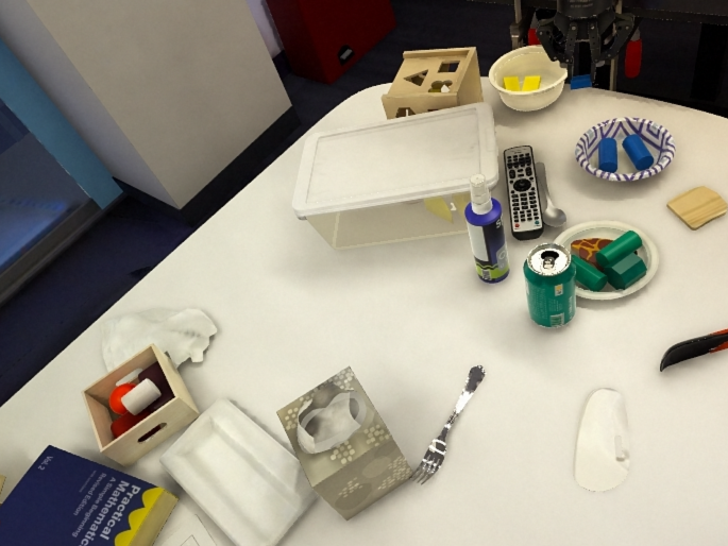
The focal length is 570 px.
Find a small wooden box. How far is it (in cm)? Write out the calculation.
Pixel: (170, 419)
Endpoints: (112, 370), (161, 443)
Size in the image = sqrt((161 - 112)^2 + (443 - 370)^2) = 88 px
Actual size: about 14.4 cm
Distance from the camera = focal length * actual size / size in the image = 570 * 14.4 / 88 = 93.3 cm
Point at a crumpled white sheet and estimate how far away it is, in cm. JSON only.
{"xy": [120, 342], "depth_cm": 99.9}
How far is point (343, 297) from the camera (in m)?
0.952
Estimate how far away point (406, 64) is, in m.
1.073
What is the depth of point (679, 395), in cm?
71.3
